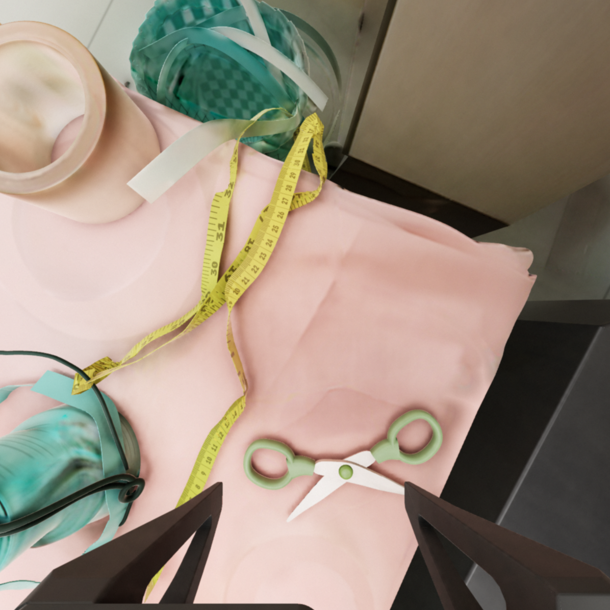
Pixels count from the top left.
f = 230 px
Prompt: Is distance camera to the yellow measuring tape @ 280,206 smaller than 0.09m?
a. Yes
b. No
Response: b

Prompt: Does the camera see the surface at 378,141 from a shorter distance than the small turquoise strip roll @ 95,461?
a. No
b. Yes
Response: a

Prompt: How much distance separates the camera from the surface at 215,527?
a. 0.11m
b. 0.06m
c. 0.22m
d. 0.42m
Response: a

